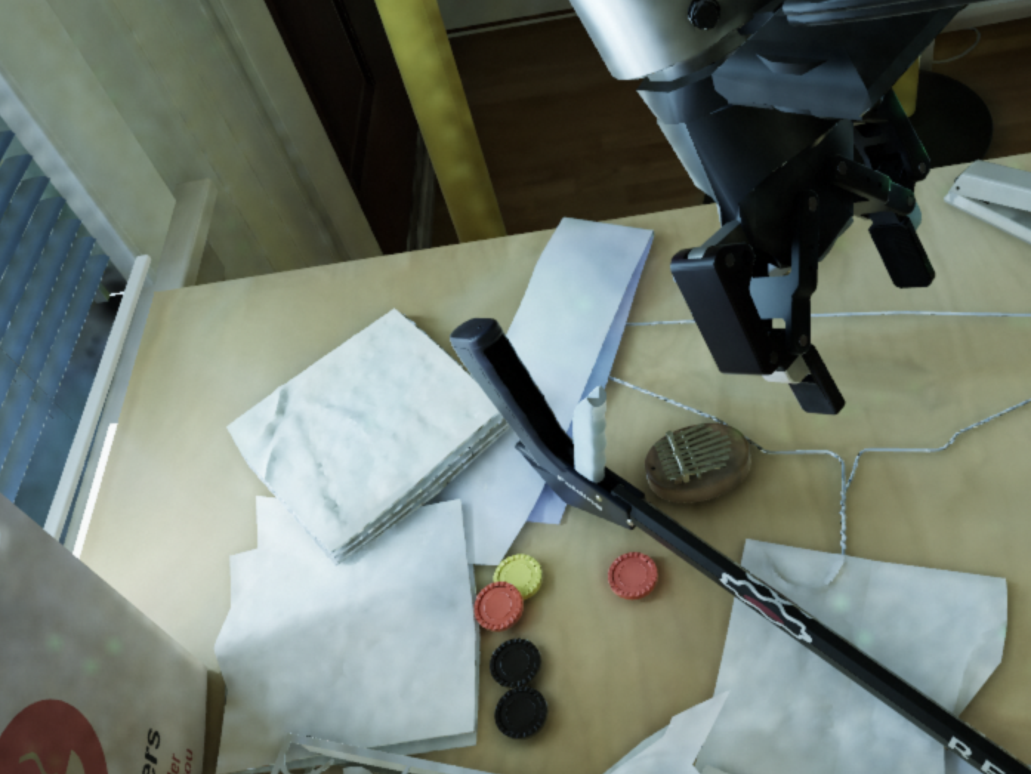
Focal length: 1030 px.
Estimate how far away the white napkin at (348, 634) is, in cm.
64.8
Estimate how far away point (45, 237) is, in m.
0.83
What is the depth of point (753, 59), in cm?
33.1
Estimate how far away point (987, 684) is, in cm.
59.3
